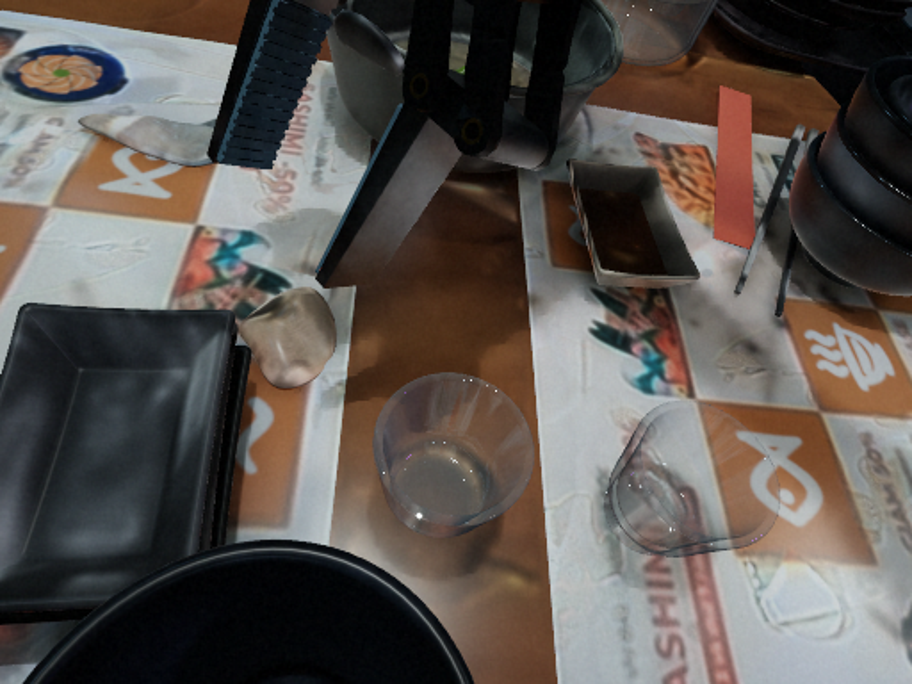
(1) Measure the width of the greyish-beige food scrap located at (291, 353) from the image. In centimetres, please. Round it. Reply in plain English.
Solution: My estimate is 4cm.
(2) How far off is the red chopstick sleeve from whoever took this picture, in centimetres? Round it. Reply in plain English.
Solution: Maybe 44cm.
